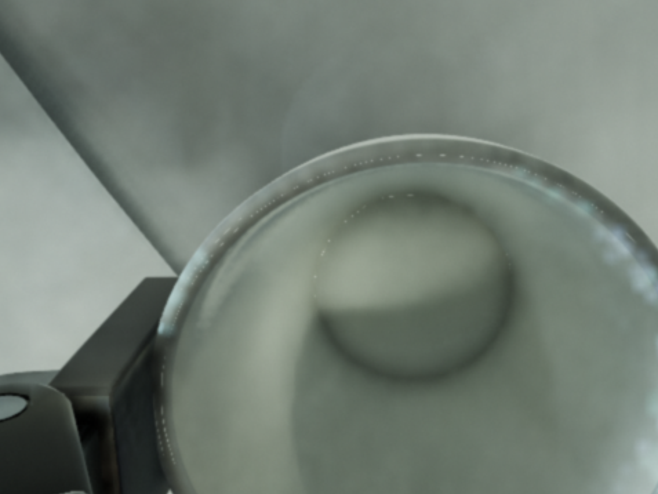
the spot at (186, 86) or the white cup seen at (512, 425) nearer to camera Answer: the white cup seen at (512, 425)
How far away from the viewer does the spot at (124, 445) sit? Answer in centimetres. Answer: about 8.2 cm
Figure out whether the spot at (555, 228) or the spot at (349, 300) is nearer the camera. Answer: the spot at (555, 228)
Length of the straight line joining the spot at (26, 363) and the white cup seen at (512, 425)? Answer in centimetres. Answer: about 10.0 cm
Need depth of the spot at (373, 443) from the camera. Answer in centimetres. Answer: about 12.5 cm
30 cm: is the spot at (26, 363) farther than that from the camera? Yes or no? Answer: no
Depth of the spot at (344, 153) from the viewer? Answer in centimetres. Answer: about 8.2 cm
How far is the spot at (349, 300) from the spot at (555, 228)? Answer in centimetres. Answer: about 3.9 cm
